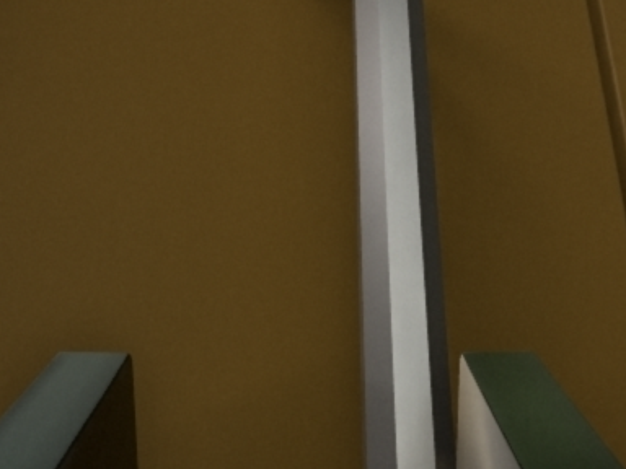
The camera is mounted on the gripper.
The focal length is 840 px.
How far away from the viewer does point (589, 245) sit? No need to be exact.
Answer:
around 16 cm
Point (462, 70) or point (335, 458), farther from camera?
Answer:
point (462, 70)
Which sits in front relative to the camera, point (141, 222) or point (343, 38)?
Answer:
point (141, 222)
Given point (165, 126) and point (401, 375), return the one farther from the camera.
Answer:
point (165, 126)
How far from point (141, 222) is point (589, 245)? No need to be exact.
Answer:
around 9 cm
